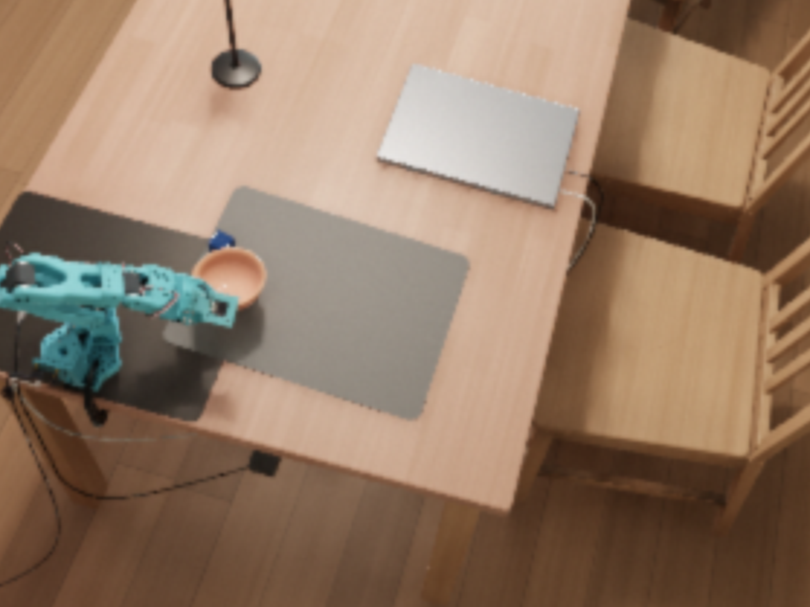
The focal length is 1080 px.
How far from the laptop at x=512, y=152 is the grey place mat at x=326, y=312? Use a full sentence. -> Measured point to point, the grey place mat at x=326, y=312 and the laptop at x=512, y=152 are 0.42 m apart.
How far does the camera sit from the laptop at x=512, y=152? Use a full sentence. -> The camera sees the laptop at x=512, y=152 at a depth of 1.82 m.
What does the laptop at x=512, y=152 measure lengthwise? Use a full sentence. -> Measured along its longest side, the laptop at x=512, y=152 is about 0.30 m.
